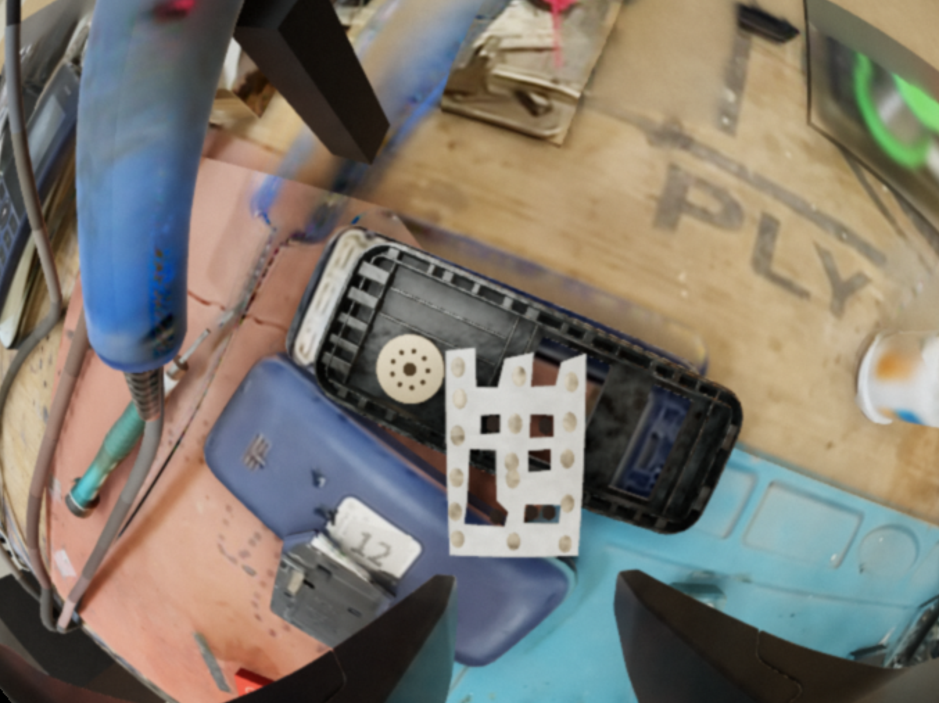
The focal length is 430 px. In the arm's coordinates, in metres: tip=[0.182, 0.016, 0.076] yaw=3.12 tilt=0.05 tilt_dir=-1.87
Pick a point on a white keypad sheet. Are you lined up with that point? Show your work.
White keypad sheet: pixel (484, 541)
Spot straight below the gripper: (529, 551)
Offset right in the picture ≈ -0.010 m
Offset up in the picture ≈ 0.004 m
Picture right, in the arm's axes = (cos(yaw), sin(yaw)) = (cos(3.12), sin(3.12)) = (-1.000, 0.022)
Picture up, in the arm's axes = (-sin(yaw), cos(yaw)) = (-0.022, -1.000)
Move = offset right * picture right + offset up * picture up = -0.010 * (-1.000, 0.022) + 0.004 * (-0.022, -1.000) = (0.010, -0.004) m
Target = tip + move = (0.182, 0.016) + (0.010, -0.004) = (0.192, 0.012) m
Distance to move = sqrt(0.010^2 + (-0.004)^2) = 0.011 m
Lined up (within 0.02 m)? 0.011 < 0.02, so yes
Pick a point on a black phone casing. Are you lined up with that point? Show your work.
Black phone casing: pixel (382, 362)
Spot straight below the gripper: (529, 551)
Offset right in the picture ≈ -0.036 m
Offset up in the picture ≈ 0.047 m
Picture right, in the arm's axes = (cos(yaw), sin(yaw)) = (cos(3.12), sin(3.12)) = (-1.000, 0.022)
Picture up, in the arm's axes = (-sin(yaw), cos(yaw)) = (-0.022, -1.000)
Move = offset right * picture right + offset up * picture up = -0.036 * (-1.000, 0.022) + 0.047 * (-0.022, -1.000) = (0.035, -0.048) m
Target = tip + move = (0.182, 0.016) + (0.035, -0.048) = (0.217, -0.032) m
Distance to move = sqrt(0.035^2 + (-0.048)^2) = 0.059 m
Lined up (within 0.02 m)? 0.059 >= 0.02, so no
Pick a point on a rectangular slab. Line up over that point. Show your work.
Rectangular slab: pixel (570, 0)
Spot straight below the gripper: (529, 551)
Offset right in the picture ≈ 0.018 m
Offset up in the picture ≈ 0.172 m
Picture right, in the arm's axes = (cos(yaw), sin(yaw)) = (cos(3.12), sin(3.12)) = (-1.000, 0.022)
Picture up, in the arm's axes = (-sin(yaw), cos(yaw)) = (-0.022, -1.000)
Move = offset right * picture right + offset up * picture up = 0.018 * (-1.000, 0.022) + 0.172 * (-0.022, -1.000) = (-0.022, -0.172) m
Target = tip + move = (0.182, 0.016) + (-0.022, -0.172) = (0.160, -0.156) m
Distance to move = sqrt((-0.022)^2 + (-0.172)^2) = 0.173 m
Lined up to begin with (within 0.02 m)? 0.173 >= 0.02, so no
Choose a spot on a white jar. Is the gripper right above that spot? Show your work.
White jar: pixel (889, 375)
Spot straight below the gripper: (529, 551)
Offset right in the picture ≈ 0.125 m
Offset up in the picture ≈ 0.038 m
Picture right, in the arm's axes = (cos(yaw), sin(yaw)) = (cos(3.12), sin(3.12)) = (-1.000, 0.022)
Picture up, in the arm's axes = (-sin(yaw), cos(yaw)) = (-0.022, -1.000)
Move = offset right * picture right + offset up * picture up = 0.125 * (-1.000, 0.022) + 0.038 * (-0.022, -1.000) = (-0.126, -0.035) m
Target = tip + move = (0.182, 0.016) + (-0.126, -0.035) = (0.056, -0.019) m
Distance to move = sqrt((-0.126)^2 + (-0.035)^2) = 0.131 m
Lined up (within 0.02 m)? 0.131 >= 0.02, so no
